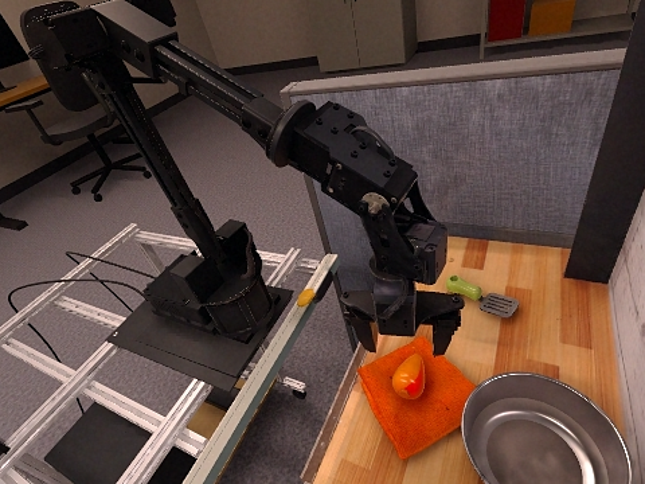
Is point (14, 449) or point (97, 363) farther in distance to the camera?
point (97, 363)

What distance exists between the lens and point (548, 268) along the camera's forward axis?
0.49 meters

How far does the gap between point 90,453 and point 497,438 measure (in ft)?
2.43

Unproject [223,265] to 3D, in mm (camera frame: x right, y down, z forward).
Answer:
(-134, 32, 490)

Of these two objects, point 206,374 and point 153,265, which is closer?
point 206,374

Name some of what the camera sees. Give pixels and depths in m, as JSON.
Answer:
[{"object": "orange carrot", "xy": [407, 377], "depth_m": 0.370}]

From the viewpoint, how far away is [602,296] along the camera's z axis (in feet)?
1.44

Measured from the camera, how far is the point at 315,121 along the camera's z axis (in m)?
0.24

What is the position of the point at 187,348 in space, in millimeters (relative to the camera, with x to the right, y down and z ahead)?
(-190, 150, 505)

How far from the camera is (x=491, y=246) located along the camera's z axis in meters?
0.54

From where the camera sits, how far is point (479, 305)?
0.47m

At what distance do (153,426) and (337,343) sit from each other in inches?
31.07

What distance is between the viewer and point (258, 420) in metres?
1.04

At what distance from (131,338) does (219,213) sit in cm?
154.2

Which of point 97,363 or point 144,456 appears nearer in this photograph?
point 144,456

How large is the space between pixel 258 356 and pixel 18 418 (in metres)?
0.86

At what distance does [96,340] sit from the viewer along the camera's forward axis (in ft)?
4.74

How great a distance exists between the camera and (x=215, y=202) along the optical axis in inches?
84.36
